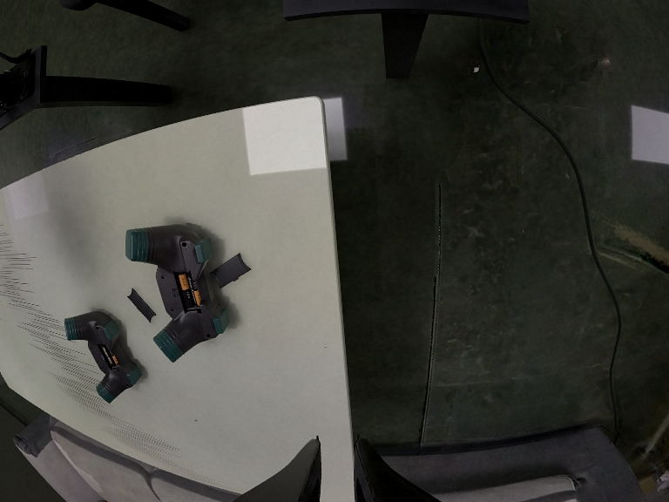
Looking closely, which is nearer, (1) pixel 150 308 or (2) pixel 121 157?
(2) pixel 121 157

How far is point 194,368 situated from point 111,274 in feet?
0.59

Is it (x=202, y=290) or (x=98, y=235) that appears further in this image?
(x=98, y=235)

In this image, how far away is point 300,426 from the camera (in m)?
0.42

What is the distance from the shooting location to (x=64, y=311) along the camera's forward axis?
447 mm

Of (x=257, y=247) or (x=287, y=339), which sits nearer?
(x=257, y=247)

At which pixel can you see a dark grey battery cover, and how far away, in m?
(148, 315), 0.393 m

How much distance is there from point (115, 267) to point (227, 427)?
0.30 meters

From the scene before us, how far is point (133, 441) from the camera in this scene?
55.9 centimetres

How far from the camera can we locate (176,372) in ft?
1.40

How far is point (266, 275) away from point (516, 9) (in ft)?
1.19

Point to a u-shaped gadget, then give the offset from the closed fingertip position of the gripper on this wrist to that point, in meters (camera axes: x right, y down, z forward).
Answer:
(112, 383), offset (-0.359, 0.130, 0.291)

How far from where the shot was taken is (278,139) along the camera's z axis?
0.29 meters

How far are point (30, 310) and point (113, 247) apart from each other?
0.42m

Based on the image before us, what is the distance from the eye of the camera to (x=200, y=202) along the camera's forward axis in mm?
324

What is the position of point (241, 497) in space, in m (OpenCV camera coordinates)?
(-0.023, 0.061, 0.062)

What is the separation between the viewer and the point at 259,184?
30.7cm

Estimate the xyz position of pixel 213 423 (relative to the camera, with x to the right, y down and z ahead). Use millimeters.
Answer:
(-198, 283, 455)

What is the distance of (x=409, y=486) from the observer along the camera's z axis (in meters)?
0.07

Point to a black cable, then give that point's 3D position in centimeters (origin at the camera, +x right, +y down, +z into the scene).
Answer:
[548, 128], at (50.1, -28.7, 60.9)
